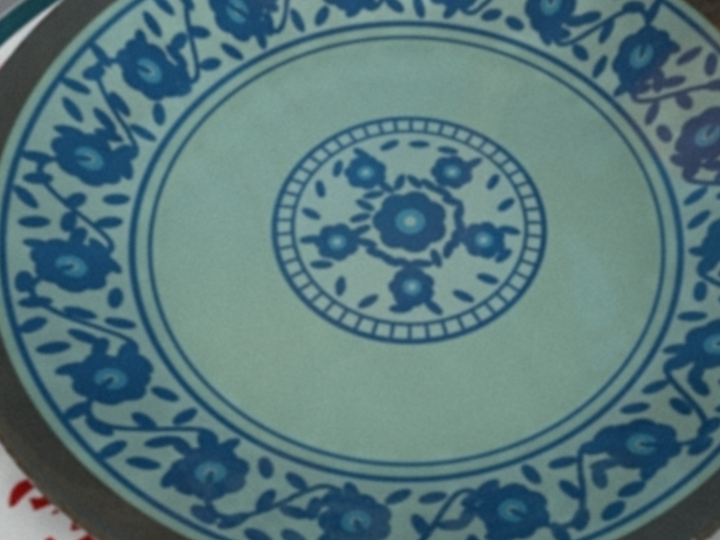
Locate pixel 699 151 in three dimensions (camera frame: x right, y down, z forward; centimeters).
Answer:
(6.3, -2.2, 16.7)

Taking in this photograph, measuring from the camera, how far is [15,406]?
13.5 cm

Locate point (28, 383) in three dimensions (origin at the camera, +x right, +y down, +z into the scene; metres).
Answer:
(-0.047, 0.016, 0.138)

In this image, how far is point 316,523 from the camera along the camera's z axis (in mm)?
132

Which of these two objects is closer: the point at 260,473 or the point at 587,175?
the point at 260,473

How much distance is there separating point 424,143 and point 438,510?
73 mm

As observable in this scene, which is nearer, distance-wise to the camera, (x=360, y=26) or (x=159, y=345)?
(x=159, y=345)

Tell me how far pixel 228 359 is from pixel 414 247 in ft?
0.124

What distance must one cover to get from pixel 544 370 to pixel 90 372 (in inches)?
2.80

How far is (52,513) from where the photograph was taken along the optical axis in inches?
5.71

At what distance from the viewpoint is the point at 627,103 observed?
17.8 centimetres

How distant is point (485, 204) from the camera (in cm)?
17.0

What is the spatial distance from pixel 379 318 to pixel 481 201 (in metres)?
0.031

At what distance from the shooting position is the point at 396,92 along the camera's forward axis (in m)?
0.186

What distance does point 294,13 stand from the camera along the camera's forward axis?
191 millimetres

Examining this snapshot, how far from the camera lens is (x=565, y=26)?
186 millimetres

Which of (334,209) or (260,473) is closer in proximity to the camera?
(260,473)
